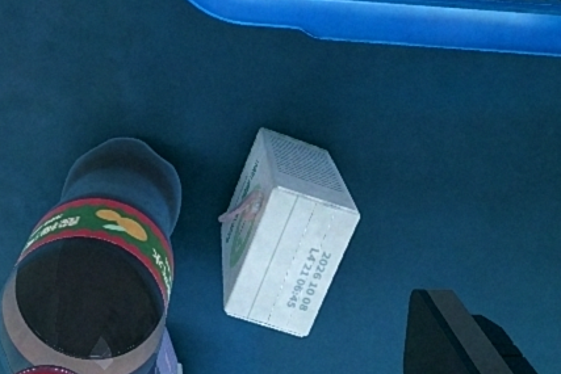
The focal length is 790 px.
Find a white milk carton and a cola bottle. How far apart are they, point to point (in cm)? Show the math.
White milk carton: pixel (283, 242), depth ≈ 34.4 cm
Cola bottle: pixel (113, 315), depth ≈ 26.3 cm
Gap across the image ≈ 6.9 cm
Depth gap = 34.4 − 26.3 = 8.1 cm
Total distance = √(gap across the image² + depth gap²) = √(6.9² + 8.1²) = 10.6 cm
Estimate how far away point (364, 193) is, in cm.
44.6
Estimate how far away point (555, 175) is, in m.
0.439
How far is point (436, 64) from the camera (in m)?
0.421
